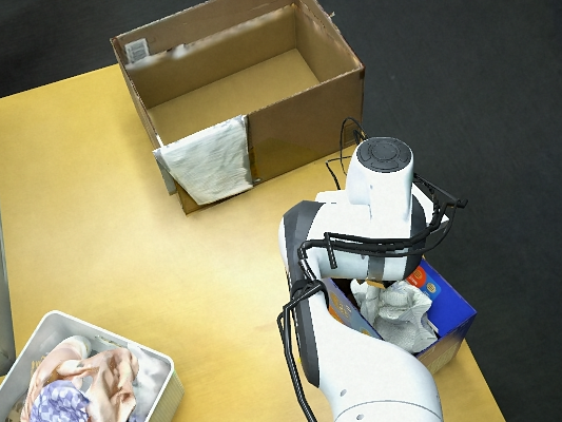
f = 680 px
Operator: I want to know how far the peach cloth at (x=109, y=401) is from the camera. Tell me briefly.
Robot: 1.15 m.
Operator: I want to know how far the point at (x=274, y=251) is from the camera. Tell me briefly.
Robot: 1.53 m.
Operator: I want to know how far the white towel at (x=195, y=168) is from the camera. Tell me briefly.
Robot: 1.44 m.
Operator: I want to know how far the point at (x=335, y=20) is from the camera. Tell me briefly.
Robot: 2.90 m.
